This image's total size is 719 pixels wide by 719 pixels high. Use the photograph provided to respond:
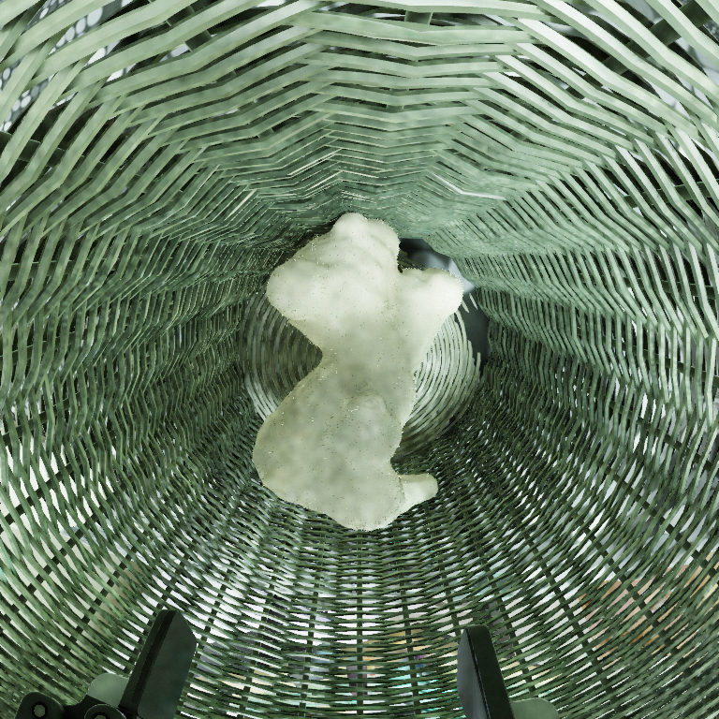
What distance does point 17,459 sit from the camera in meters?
0.072

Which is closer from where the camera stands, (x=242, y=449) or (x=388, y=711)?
(x=388, y=711)

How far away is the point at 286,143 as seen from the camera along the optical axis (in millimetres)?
67

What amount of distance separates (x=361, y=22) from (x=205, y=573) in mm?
218

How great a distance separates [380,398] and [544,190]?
3.86 inches

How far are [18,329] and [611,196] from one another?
14.4 cm

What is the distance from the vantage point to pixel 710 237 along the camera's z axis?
0.164ft

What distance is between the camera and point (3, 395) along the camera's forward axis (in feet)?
0.200

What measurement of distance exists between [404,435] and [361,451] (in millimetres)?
132

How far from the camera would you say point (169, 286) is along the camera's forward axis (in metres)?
0.125

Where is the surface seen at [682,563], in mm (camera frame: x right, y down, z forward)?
(118, 75, 80)

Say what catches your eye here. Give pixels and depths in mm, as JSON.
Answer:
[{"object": "wicker basket", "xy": [215, 318], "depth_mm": 201}, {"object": "white teddy bear", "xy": [328, 463], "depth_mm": 164}]

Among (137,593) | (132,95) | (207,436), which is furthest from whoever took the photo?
(207,436)

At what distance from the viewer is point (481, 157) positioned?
0.078m

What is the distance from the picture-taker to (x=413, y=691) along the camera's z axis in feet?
0.420

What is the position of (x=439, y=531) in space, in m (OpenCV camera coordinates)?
(0.052, 0.111, 0.213)

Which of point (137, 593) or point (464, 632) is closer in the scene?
point (464, 632)

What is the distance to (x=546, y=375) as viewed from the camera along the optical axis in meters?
0.180
